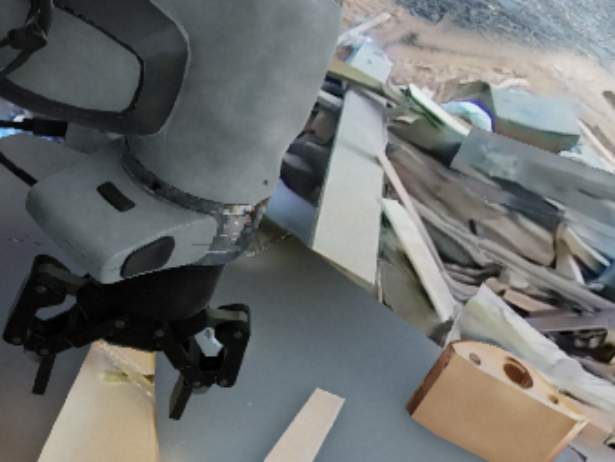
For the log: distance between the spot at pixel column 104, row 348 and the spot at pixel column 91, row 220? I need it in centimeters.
23.5 centimetres.
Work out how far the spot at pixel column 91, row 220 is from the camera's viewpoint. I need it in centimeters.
40.6 centimetres.
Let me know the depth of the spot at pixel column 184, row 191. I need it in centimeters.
41.9 centimetres.
